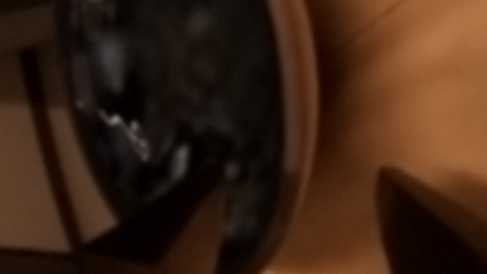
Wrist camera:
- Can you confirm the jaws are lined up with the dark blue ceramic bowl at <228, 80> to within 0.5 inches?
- no
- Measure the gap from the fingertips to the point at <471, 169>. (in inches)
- 2.3 inches
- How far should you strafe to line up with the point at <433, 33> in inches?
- 1.7 inches right
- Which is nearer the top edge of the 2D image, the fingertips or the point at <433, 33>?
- the point at <433, 33>
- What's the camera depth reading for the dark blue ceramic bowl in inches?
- 7.5 inches
